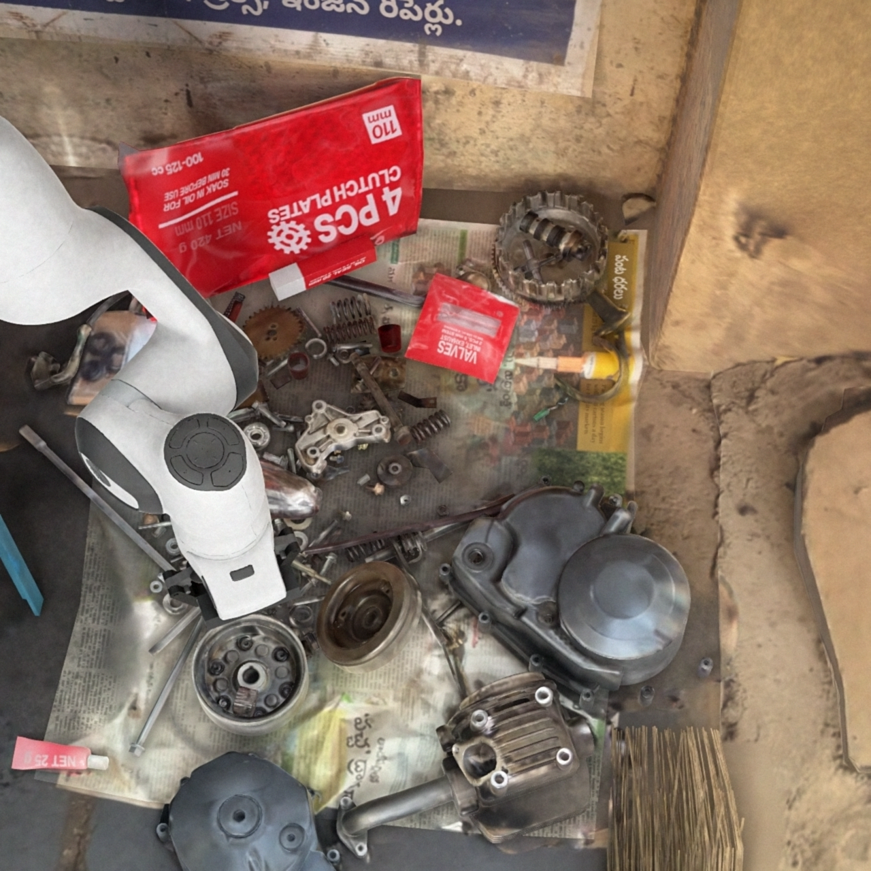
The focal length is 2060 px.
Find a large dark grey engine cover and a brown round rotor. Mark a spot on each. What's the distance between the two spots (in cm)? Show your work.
Large dark grey engine cover: at (628, 584), depth ≈ 197.7 cm
Brown round rotor: at (384, 592), depth ≈ 201.6 cm
Gap across the image ≈ 23.5 cm
Depth gap = 201.6 − 197.7 = 3.9 cm
Distance = √(gap across the image² + depth gap²) = √(23.5² + 3.9²) = 23.8 cm
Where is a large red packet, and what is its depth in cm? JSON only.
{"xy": [276, 197], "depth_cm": 209.5}
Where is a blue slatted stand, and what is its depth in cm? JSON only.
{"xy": [30, 586], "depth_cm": 200.5}
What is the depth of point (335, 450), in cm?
212.7
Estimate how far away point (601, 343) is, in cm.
217.7
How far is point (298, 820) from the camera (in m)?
1.919
